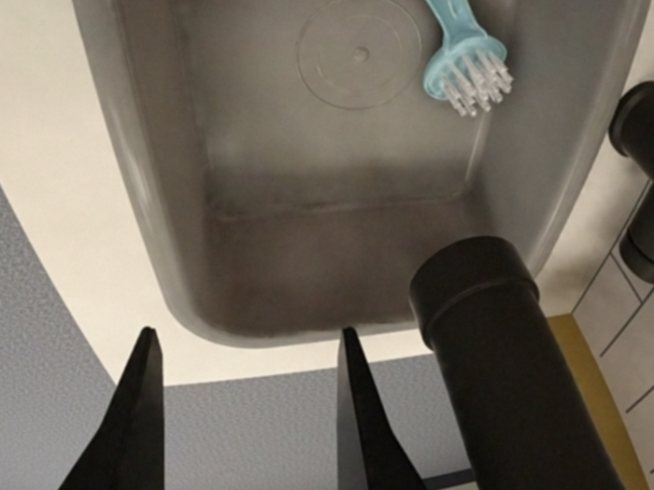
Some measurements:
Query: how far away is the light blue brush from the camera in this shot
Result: It's about 0.172 meters away.
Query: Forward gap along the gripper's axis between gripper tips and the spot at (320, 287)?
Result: 0.094 meters from the fingertips.
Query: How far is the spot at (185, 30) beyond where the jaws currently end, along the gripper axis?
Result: 0.126 meters or so.
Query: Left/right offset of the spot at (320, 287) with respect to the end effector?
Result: For the spot at (320, 287): 0.030 meters right.
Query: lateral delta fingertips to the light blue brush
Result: It comes to 0.086 meters right.
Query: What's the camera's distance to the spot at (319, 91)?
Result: Estimated at 0.203 meters.
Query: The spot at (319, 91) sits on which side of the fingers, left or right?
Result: It's right for the spot at (319, 91).
